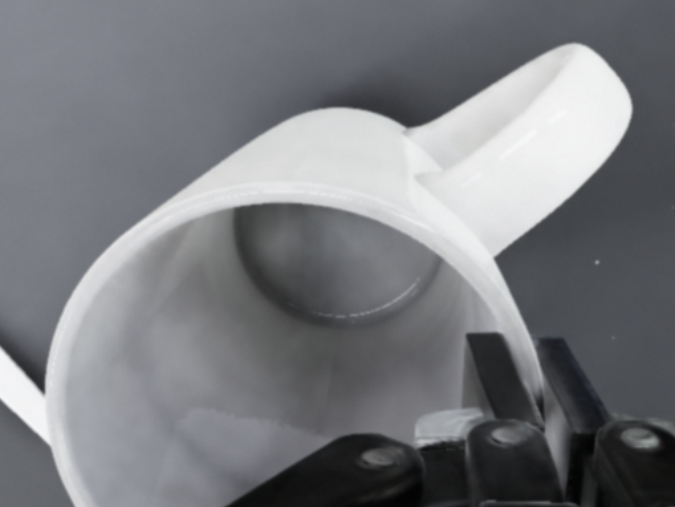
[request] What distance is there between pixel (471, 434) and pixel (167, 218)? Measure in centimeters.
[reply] Around 5.8 cm.
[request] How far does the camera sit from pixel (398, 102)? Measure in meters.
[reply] Around 0.280 m.
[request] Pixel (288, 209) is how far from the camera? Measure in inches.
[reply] Around 10.8 in.
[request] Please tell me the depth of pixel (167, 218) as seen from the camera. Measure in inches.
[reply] Around 5.8 in.
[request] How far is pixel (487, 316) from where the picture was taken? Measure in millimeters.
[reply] Around 198 mm.
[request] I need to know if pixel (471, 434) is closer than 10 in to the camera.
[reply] Yep.
